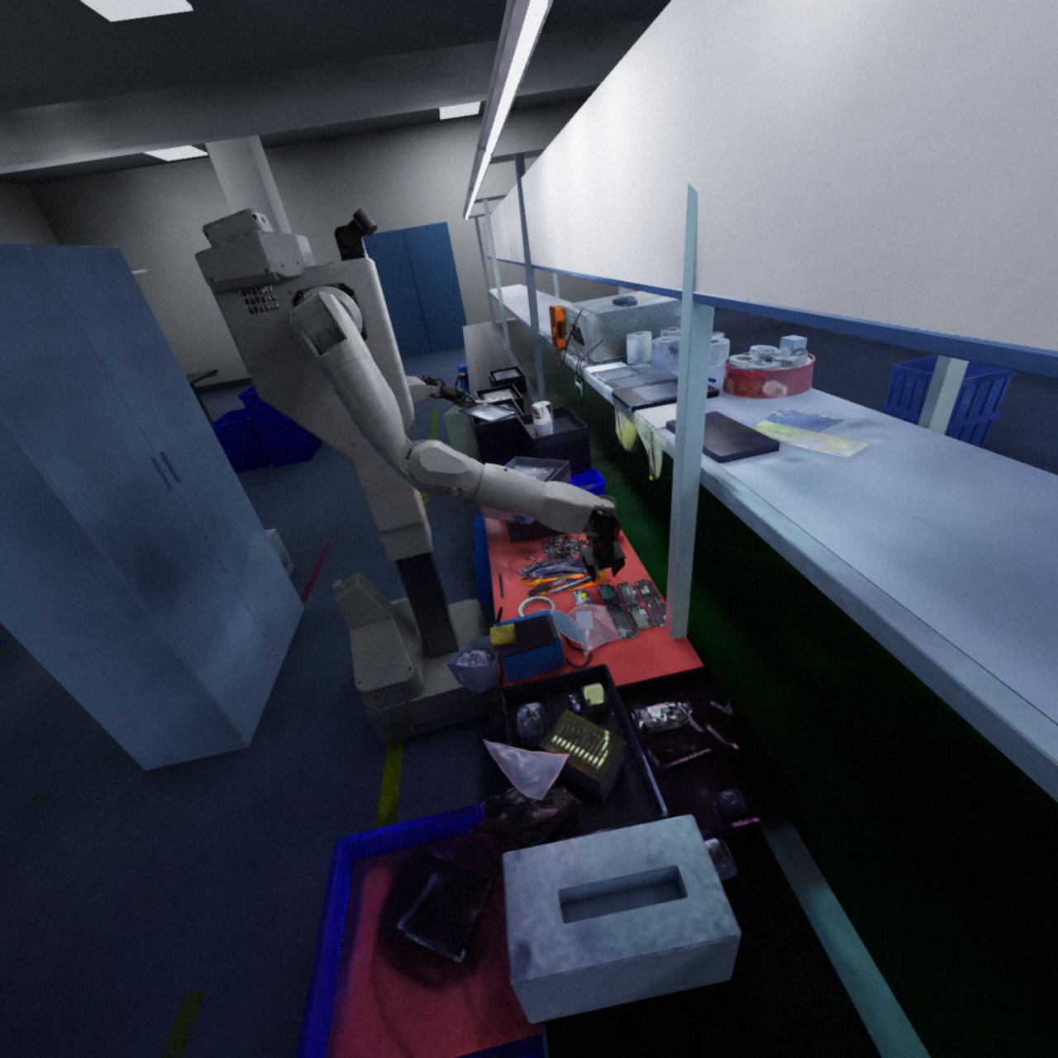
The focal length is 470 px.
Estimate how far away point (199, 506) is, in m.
1.92
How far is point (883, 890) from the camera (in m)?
0.68
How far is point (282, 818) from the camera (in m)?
1.65
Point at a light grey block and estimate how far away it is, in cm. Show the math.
Position in the image: (663, 890)
Edges: (507, 940), (725, 892)
Size in the image = sqrt((725 - 507)**2 + (940 - 892)**2) = 223 px
True size ~ 27.4 cm
Distance from the camera = focal length * true size / size in the image = 470 * 27.4 / 223 = 57.7 cm
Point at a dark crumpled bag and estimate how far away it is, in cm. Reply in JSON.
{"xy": [556, 808], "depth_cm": 69.0}
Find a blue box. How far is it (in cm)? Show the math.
Position in the image: (544, 655)
Edges: (498, 654), (561, 637)
Size in the image = sqrt((561 - 498)**2 + (654 - 637)**2) = 65 px
True size ~ 14.4 cm
Distance from the camera = focal length * true size / size in the image = 470 * 14.4 / 65 = 104.1 cm
